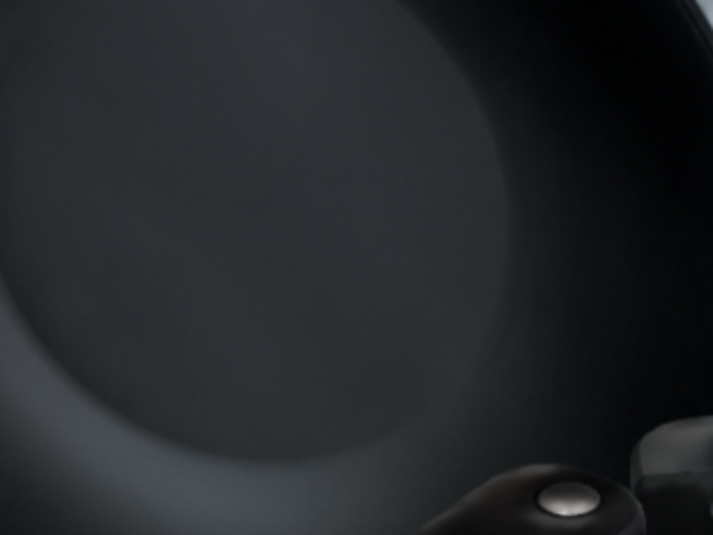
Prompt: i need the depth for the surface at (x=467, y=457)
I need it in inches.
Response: 9.2

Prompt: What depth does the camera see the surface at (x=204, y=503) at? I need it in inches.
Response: 9.9

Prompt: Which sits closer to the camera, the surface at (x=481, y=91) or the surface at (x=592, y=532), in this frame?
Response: surface at (x=592, y=532)

